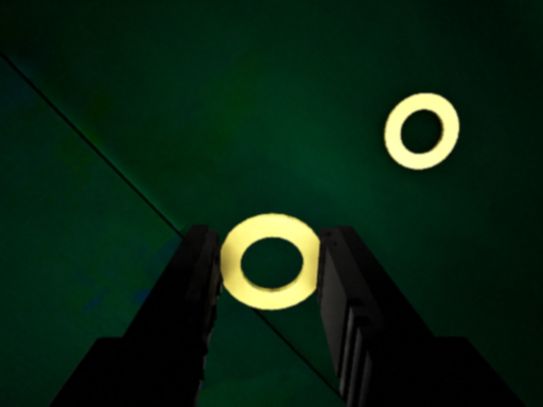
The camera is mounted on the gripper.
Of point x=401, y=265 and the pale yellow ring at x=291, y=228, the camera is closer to the pale yellow ring at x=291, y=228.
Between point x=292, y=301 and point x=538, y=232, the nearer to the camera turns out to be point x=292, y=301.
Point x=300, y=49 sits 9.9 centimetres from the camera.
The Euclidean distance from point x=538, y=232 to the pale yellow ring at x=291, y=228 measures 10.1 centimetres.
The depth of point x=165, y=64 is 9.9 centimetres.
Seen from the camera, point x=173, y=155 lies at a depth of 10.5 centimetres.
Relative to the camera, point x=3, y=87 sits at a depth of 9.7 centimetres.
